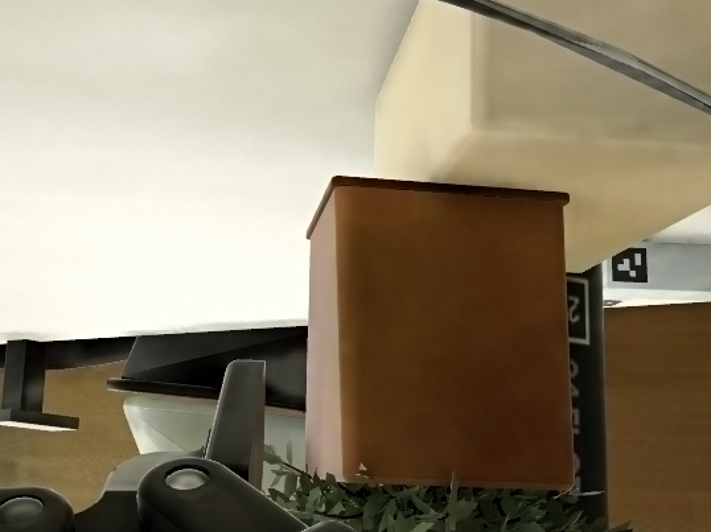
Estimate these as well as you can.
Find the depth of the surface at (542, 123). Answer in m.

0.194 m.

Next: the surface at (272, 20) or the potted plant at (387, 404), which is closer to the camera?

The potted plant at (387, 404).

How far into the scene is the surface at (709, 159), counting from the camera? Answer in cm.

20.8 cm.

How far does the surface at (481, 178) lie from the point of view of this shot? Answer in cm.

22.5 cm.

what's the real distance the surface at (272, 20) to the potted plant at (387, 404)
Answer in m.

0.131 m.

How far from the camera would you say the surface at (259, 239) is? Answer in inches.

21.4 in.

